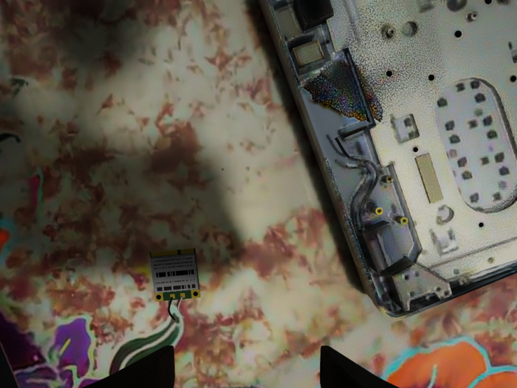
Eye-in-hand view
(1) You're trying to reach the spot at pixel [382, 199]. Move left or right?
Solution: right
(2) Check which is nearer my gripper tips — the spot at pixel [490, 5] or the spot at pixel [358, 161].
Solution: the spot at pixel [358, 161]
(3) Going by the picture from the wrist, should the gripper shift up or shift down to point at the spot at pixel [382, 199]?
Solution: up
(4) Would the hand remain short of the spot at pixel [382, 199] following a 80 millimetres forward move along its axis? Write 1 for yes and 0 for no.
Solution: 0
